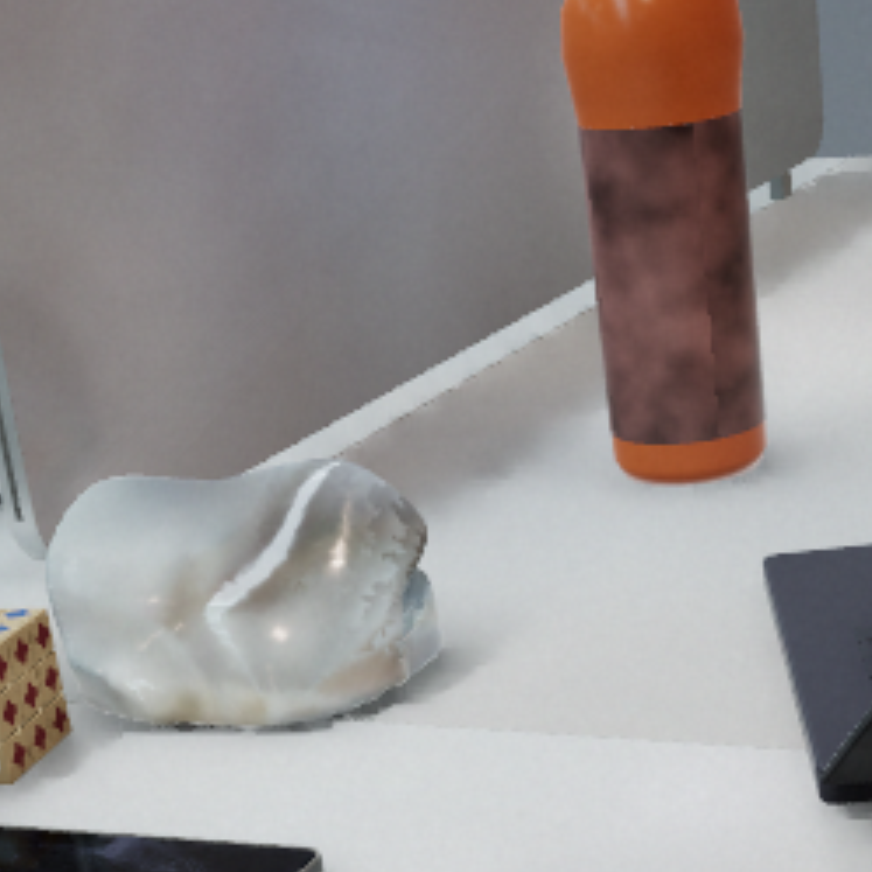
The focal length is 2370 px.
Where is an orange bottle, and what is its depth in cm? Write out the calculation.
Pixel: (663, 204)
Edges: (585, 200), (748, 189)
Span in pixels = √((748 − 585)² + (200 − 189)²) = 163 px
Actual span ≈ 8.6 cm
Depth = focal length × actual span ÷ span in pixels = 2370 × 8.6 ÷ 163 = 125.0 cm
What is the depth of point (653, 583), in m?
1.14
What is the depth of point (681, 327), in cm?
124.8
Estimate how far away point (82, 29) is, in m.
1.17
